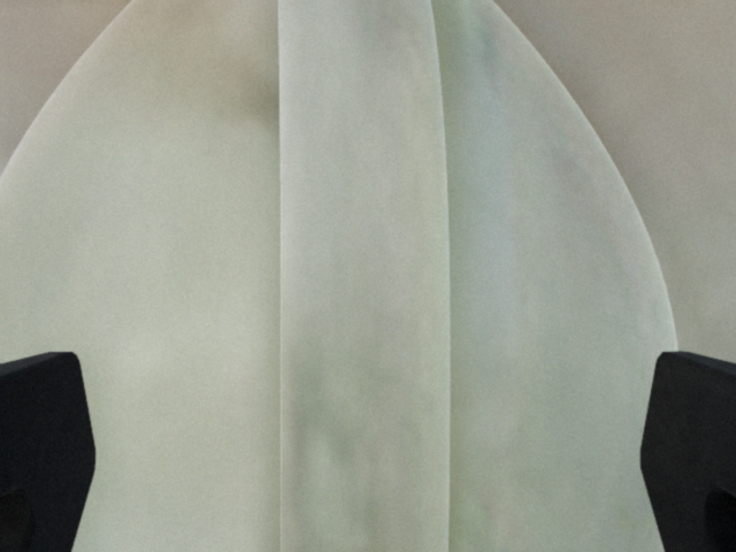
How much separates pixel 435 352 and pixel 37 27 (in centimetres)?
16.6

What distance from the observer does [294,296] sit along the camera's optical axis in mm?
92

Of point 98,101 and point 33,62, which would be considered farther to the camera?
point 33,62

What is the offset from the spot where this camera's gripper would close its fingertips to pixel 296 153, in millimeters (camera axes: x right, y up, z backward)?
(-9, 29, -16)

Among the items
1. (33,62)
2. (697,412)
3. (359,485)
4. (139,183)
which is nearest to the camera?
(697,412)

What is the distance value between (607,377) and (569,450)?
1.4 centimetres

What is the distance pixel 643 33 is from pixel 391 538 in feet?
0.452

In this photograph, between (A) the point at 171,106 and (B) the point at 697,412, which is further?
(A) the point at 171,106

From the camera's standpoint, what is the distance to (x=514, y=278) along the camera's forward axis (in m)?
0.125

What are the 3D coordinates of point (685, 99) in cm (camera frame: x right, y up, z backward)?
(7.5, 4.2, -17.5)

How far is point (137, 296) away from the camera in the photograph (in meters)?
0.114

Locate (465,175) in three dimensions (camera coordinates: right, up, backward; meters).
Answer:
(0.017, 0.017, -0.127)

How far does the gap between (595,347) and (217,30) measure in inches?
3.26

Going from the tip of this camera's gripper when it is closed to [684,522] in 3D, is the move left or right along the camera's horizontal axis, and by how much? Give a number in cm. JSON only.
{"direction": "right", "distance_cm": 2.9}

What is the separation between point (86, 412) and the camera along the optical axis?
0.078m

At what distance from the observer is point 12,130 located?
0.699 feet

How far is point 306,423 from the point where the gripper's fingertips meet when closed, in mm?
15

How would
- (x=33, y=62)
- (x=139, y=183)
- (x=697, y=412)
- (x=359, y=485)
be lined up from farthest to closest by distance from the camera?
(x=33, y=62) > (x=139, y=183) > (x=359, y=485) > (x=697, y=412)

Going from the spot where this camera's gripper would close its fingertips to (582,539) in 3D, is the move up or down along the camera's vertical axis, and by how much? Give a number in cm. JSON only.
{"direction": "down", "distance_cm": 2.9}

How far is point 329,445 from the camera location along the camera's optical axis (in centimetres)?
9.0

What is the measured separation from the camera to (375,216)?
0.090 m

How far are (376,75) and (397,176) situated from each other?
0.044 feet

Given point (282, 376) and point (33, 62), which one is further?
point (33, 62)

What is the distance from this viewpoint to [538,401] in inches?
4.87

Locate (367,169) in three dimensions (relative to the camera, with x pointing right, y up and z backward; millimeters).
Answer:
(0, 13, -91)

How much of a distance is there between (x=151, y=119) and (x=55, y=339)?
0.037 meters

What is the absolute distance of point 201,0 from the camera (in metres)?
0.126
